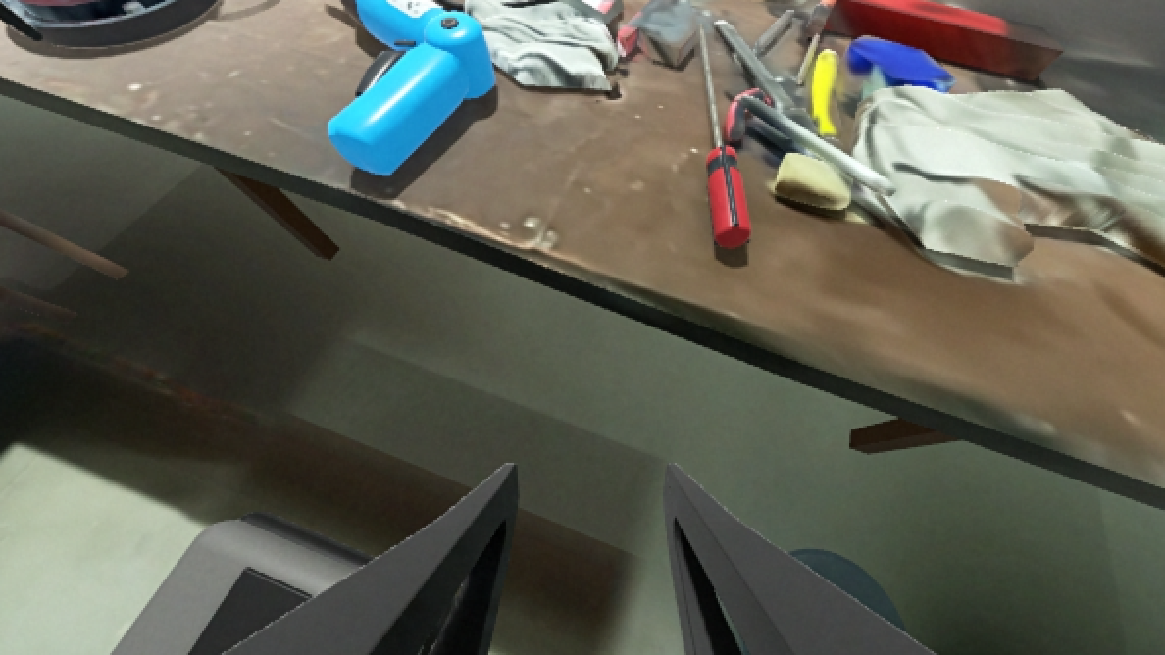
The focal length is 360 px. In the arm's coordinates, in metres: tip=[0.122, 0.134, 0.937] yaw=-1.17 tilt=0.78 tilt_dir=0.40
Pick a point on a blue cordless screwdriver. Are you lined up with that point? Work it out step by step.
Blue cordless screwdriver: pixel (369, 140)
Spot straight below the gripper: (593, 493)
Gap right in the picture ≈ -0.139 m
Gap up in the picture ≈ 0.190 m
Picture right, in the arm's axes = (cos(yaw), sin(yaw)) = (cos(-1.17), sin(-1.17)) = (0.390, -0.921)
Picture up, in the arm's axes = (-sin(yaw), cos(yaw)) = (0.921, 0.390)
Move = gap right × picture right + gap up × picture up = -0.139 × (0.390, -0.921) + 0.190 × (0.921, 0.390) = (0.121, 0.202) m
Goal = tip + move = (0.122, 0.134) + (0.121, 0.202) = (0.243, 0.336) m
Length of the move = √(0.121² + 0.202²) = 0.235 m
Lined up (within 0.02 m)? 0.235 ≥ 0.02, so no
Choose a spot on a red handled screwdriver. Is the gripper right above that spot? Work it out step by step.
Red handled screwdriver: pixel (724, 181)
Spot straight below the gripper: (593, 493)
Gap right in the picture ≈ 0.079 m
Gap up in the picture ≈ 0.178 m
Picture right, in the arm's axes = (cos(yaw), sin(yaw)) = (cos(-1.17), sin(-1.17)) = (0.390, -0.921)
Picture up, in the arm's axes = (-sin(yaw), cos(yaw)) = (0.921, 0.390)
Move = gap right × picture right + gap up × picture up = 0.079 × (0.390, -0.921) + 0.178 × (0.921, 0.390) = (0.195, -0.003) m
Goal = tip + move = (0.122, 0.134) + (0.195, -0.003) = (0.317, 0.131) m
Length of the move = √(0.195² + (-0.003)²) = 0.195 m
Lined up (within 0.02 m)? 0.195 ≥ 0.02, so no
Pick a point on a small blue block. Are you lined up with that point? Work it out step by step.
Small blue block: pixel (889, 67)
Spot straight below the gripper: (593, 493)
Gap right in the picture ≈ 0.234 m
Gap up in the picture ≈ 0.316 m
Picture right, in the arm's axes = (cos(yaw), sin(yaw)) = (cos(-1.17), sin(-1.17)) = (0.390, -0.921)
Picture up, in the arm's axes = (-sin(yaw), cos(yaw)) = (0.921, 0.390)
Move = gap right × picture right + gap up × picture up = 0.234 × (0.390, -0.921) + 0.316 × (0.921, 0.390) = (0.382, -0.092) m
Goal = tip + move = (0.122, 0.134) + (0.382, -0.092) = (0.504, 0.042) m
Length of the move = √(0.382² + (-0.092)²) = 0.393 m
Lined up (within 0.02 m)? 0.393 ≥ 0.02, so no
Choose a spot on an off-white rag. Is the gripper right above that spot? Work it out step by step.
Off-white rag: pixel (1040, 163)
Spot straight below the gripper: (593, 493)
Gap right in the picture ≈ 0.297 m
Gap up in the picture ≈ 0.202 m
Picture right, in the arm's axes = (cos(yaw), sin(yaw)) = (cos(-1.17), sin(-1.17)) = (0.390, -0.921)
Picture up, in the arm's axes = (-sin(yaw), cos(yaw)) = (0.921, 0.390)
Move = gap right × picture right + gap up × picture up = 0.297 × (0.390, -0.921) + 0.202 × (0.921, 0.390) = (0.302, -0.195) m
Goal = tip + move = (0.122, 0.134) + (0.302, -0.195) = (0.424, -0.061) m
Length of the move = √(0.302² + (-0.195)²) = 0.359 m
Lined up (within 0.02 m)? 0.359 ≥ 0.02, so no
